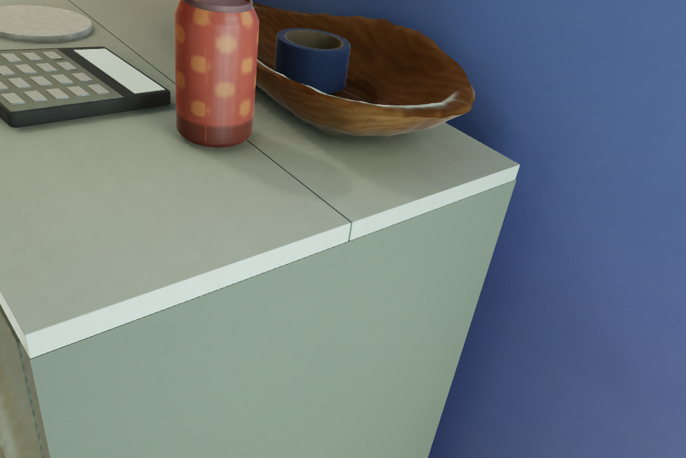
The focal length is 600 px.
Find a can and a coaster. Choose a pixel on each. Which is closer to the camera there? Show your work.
Can: pixel (231, 42), depth ≈ 47.8 cm
Coaster: pixel (56, 23), depth ≈ 69.7 cm
Depths: 47.8 < 69.7
Answer: can
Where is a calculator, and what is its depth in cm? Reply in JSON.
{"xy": [51, 80], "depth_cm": 55.1}
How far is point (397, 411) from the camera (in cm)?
71.1
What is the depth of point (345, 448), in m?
0.663
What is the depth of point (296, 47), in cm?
62.1
